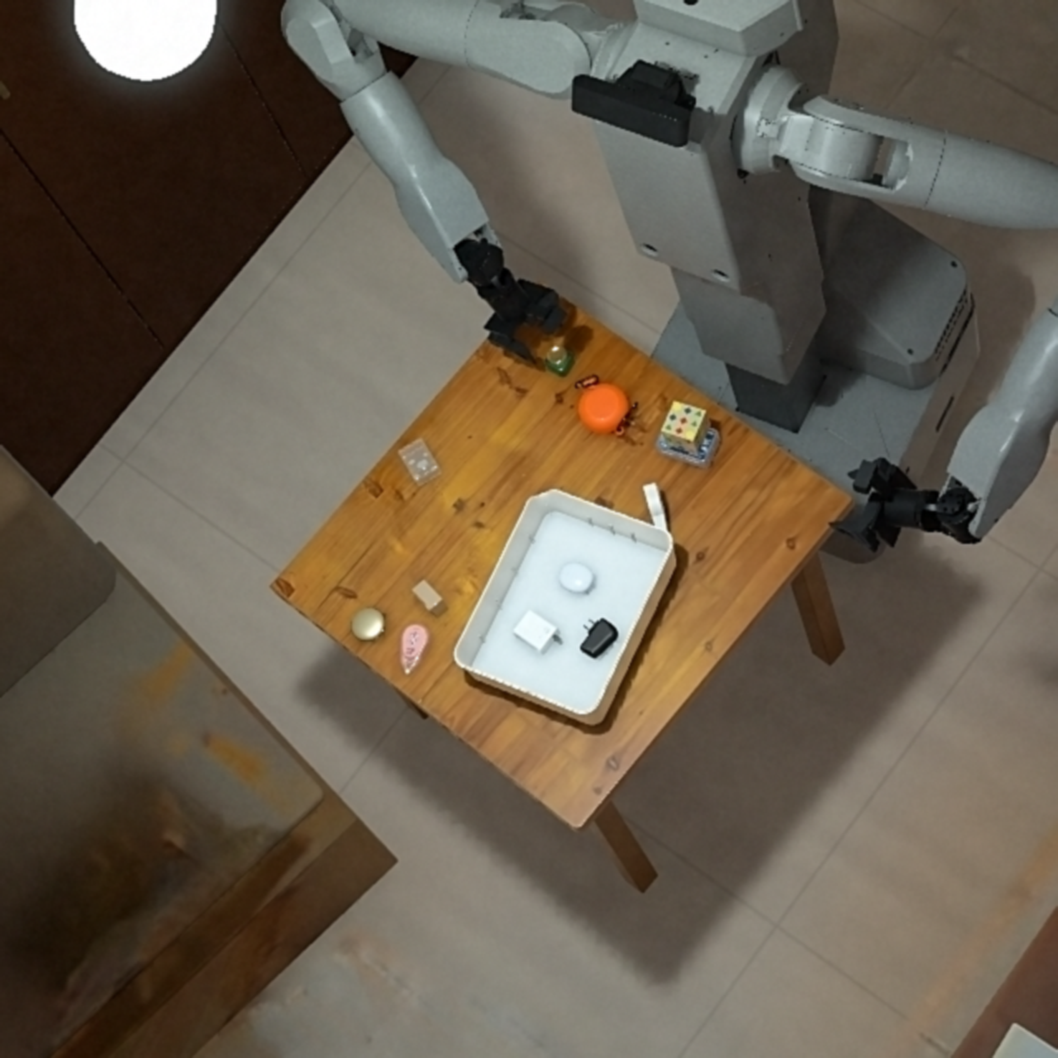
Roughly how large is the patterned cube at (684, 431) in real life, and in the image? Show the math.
Real size ≈ 6.8 cm
Opposite edges: (679, 447), (692, 406)
Size in the image = sqrt((692 - 679)^2 + (447 - 406)^2) = 43 px
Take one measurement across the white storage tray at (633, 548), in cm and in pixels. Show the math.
Real size ≈ 33.1 cm
Opposite edges: (523, 697), (611, 511)
Size in the image = sqrt((611 - 523)^2 + (697 - 511)^2) = 206 px
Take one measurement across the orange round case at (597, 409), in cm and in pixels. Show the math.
Real size ≈ 8.0 cm
Opposite edges: (587, 428), (612, 385)
Size in the image = sqrt((612 - 587)^2 + (428 - 385)^2) = 50 px
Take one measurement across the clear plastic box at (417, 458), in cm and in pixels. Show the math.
Real size ≈ 6.6 cm
Opposite edges: (409, 444), (430, 479)
Size in the image = sqrt((430 - 409)^2 + (479 - 444)^2) = 41 px
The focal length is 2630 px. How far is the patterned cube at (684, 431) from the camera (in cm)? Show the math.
Distance = focal length * real size / size in the image = 2630 * 6.8 / 43 = 415.9 cm
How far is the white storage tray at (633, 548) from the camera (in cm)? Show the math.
Distance = focal length * real size / size in the image = 2630 * 33.1 / 206 = 422.6 cm
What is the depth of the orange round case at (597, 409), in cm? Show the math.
Distance = focal length * real size / size in the image = 2630 * 8.0 / 50 = 420.8 cm
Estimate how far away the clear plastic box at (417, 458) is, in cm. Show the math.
Distance = focal length * real size / size in the image = 2630 * 6.6 / 41 = 423.4 cm
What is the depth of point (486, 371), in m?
4.323
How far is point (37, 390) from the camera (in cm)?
491.1
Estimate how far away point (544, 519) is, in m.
4.196
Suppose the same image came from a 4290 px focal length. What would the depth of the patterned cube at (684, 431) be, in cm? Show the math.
Distance = focal length * real size / size in the image = 4290 * 6.8 / 43 = 678.4 cm
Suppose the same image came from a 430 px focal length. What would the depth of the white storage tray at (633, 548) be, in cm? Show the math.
Distance = focal length * real size / size in the image = 430 * 33.1 / 206 = 69.1 cm
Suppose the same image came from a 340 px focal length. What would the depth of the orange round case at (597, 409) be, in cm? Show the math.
Distance = focal length * real size / size in the image = 340 * 8.0 / 50 = 54.4 cm
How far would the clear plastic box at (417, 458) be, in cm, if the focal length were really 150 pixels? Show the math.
Distance = focal length * real size / size in the image = 150 * 6.6 / 41 = 24.1 cm
